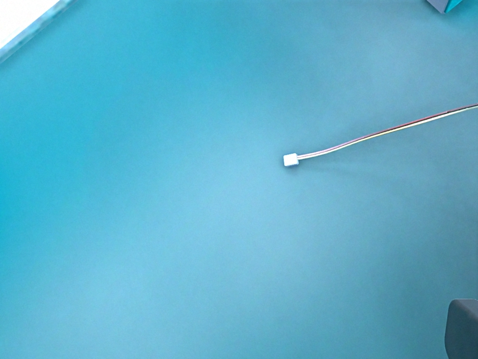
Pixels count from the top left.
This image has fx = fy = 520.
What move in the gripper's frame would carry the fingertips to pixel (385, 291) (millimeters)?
Right 76 mm, down 72 mm and forward 142 mm.

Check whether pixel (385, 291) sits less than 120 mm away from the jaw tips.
No.

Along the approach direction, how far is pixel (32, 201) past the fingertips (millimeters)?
Approx. 195 mm.

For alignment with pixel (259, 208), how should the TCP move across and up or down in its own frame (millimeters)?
Right 16 mm and down 40 mm.

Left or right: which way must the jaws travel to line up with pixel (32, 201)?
Left.

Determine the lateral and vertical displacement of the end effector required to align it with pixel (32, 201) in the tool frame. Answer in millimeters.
Left 113 mm and down 45 mm.

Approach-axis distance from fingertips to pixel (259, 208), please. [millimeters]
Approx. 172 mm.

